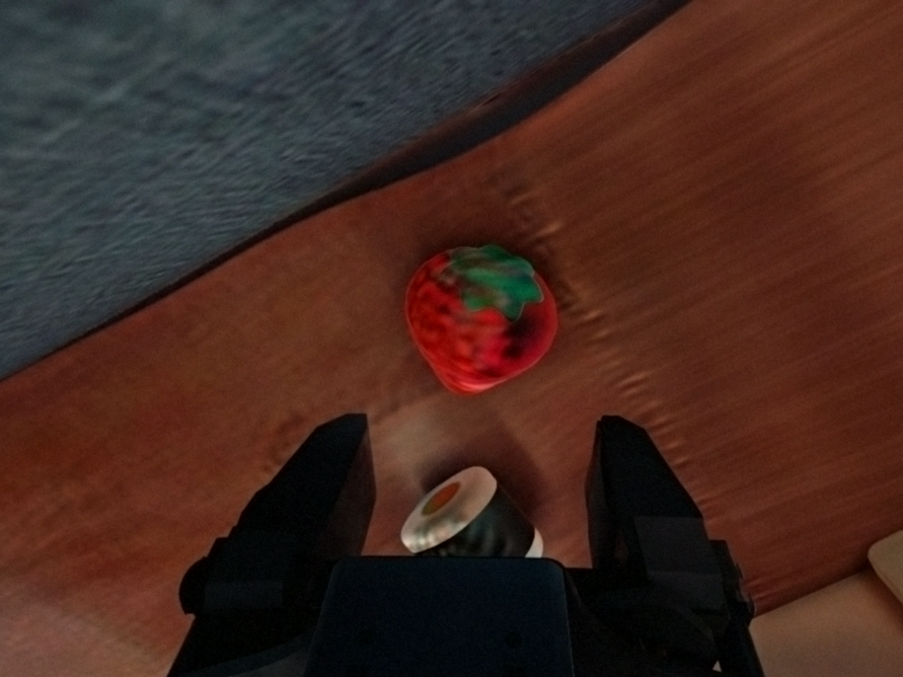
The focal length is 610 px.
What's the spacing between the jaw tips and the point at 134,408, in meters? 0.143 meters
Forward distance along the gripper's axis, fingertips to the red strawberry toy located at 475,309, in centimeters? 3.0 centimeters
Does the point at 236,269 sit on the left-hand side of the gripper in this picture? Yes
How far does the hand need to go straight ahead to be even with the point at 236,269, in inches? 2.9 inches
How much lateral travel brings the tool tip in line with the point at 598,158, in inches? 1.4 inches to the right
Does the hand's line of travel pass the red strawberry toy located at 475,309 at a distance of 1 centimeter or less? No
